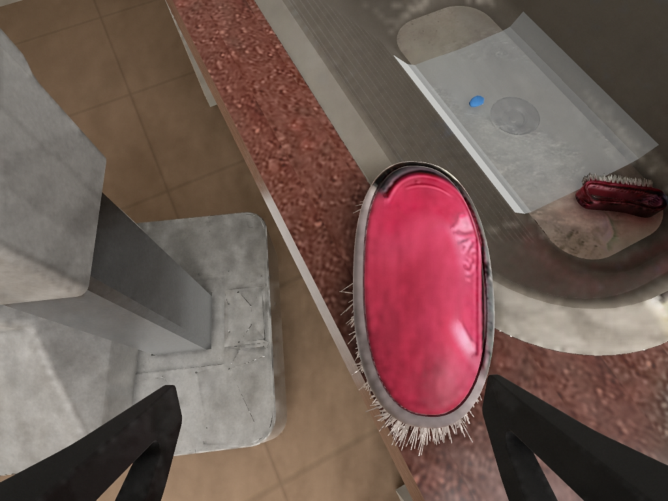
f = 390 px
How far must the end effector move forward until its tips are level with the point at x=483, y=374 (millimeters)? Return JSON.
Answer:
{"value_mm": 49}
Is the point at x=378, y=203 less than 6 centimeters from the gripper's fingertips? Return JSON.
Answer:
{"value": false}
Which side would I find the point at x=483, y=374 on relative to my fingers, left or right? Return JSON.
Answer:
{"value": "right"}
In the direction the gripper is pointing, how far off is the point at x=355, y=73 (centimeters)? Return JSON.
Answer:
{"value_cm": 31.9}
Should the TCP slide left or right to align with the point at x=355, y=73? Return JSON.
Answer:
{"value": "right"}
